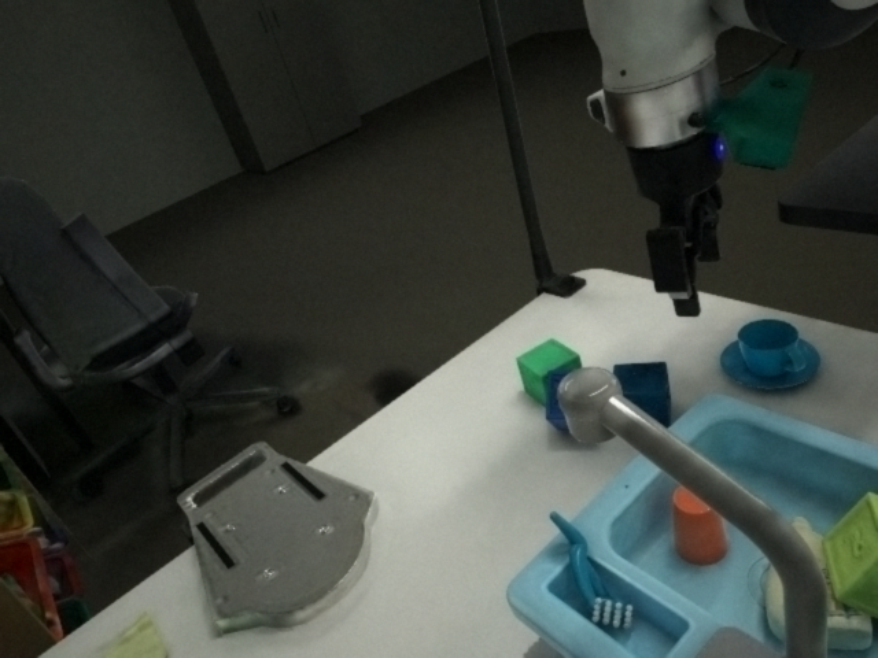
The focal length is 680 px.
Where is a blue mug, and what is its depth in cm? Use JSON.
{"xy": [779, 339], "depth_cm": 74.3}
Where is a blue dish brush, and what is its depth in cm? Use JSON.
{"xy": [609, 609], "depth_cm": 45.3}
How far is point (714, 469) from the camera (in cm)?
30.5
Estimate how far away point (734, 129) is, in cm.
50.8
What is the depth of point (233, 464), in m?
0.830
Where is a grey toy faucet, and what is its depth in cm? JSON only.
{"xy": [799, 573], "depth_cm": 28.5}
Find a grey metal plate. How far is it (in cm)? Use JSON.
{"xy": [286, 524], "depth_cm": 71.5}
